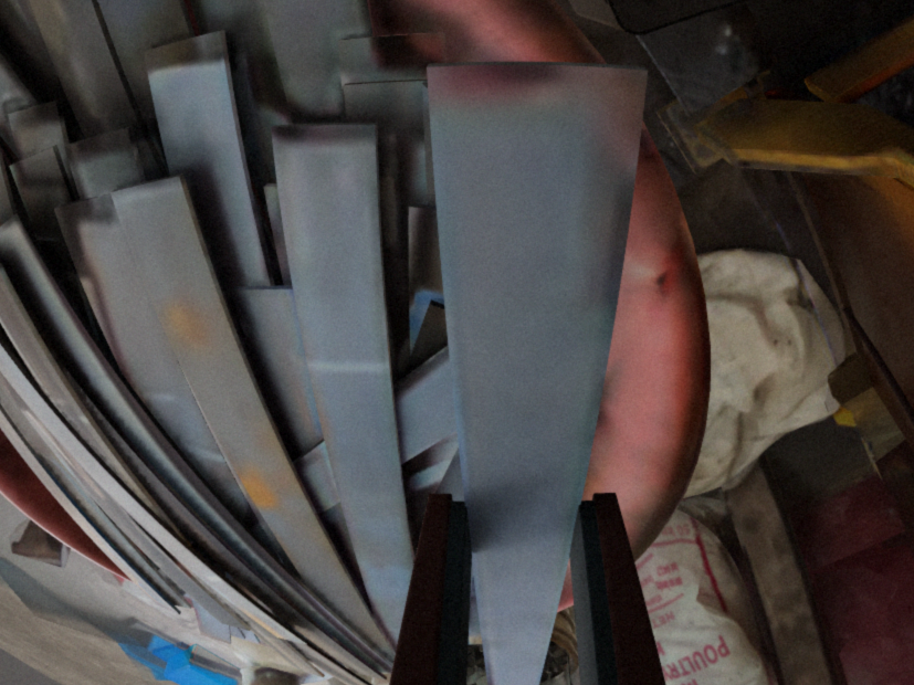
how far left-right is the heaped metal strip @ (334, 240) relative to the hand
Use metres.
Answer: 0.039 left
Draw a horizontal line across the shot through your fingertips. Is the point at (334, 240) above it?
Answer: yes
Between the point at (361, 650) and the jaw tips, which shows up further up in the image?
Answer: the jaw tips
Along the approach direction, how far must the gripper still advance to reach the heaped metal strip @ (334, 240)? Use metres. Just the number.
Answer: 0.039
